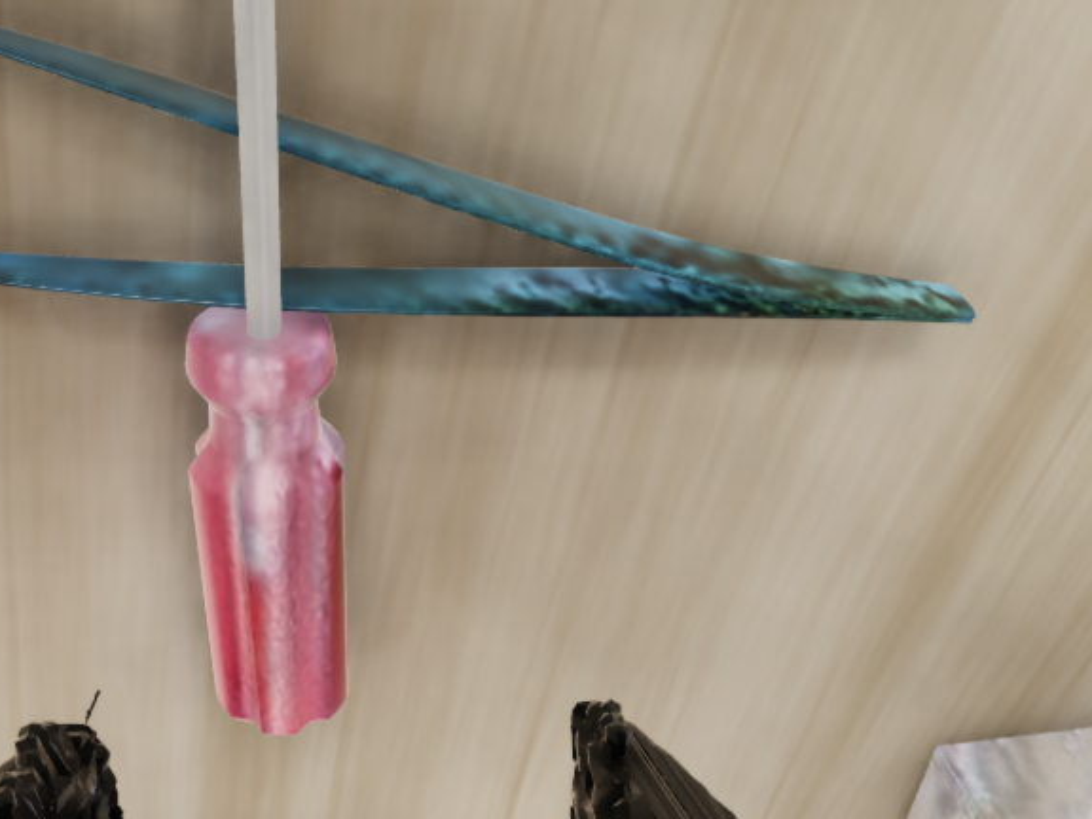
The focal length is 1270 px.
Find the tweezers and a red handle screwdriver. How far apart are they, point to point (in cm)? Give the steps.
Tweezers: at (698, 289), depth ≈ 12.7 cm
Red handle screwdriver: at (273, 571), depth ≈ 12.5 cm
Gap in the image plane ≈ 5.0 cm
Depth gap = 12.7 - 12.5 = 0.2 cm
Distance = √(gap in the image plane² + depth gap²) = √(5.0² + 0.2²) = 5.0 cm
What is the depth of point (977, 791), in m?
0.190
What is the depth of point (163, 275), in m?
0.115
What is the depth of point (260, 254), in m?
0.108
